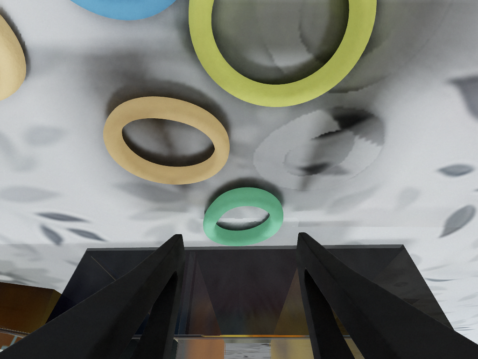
Relative to the TCP, is the green hair tie at pixel 271,206 off to the right?
Yep.

how far till the fingertips are even with the surface at 29,180
Measure in m. No need to be exact. Leave out the unit.
0.01

Need the left-right offset of the surface at 29,180 wrt the fingertips. Measure in m. No need to be exact. Leave out the unit. Use signs: + is left.
0.09

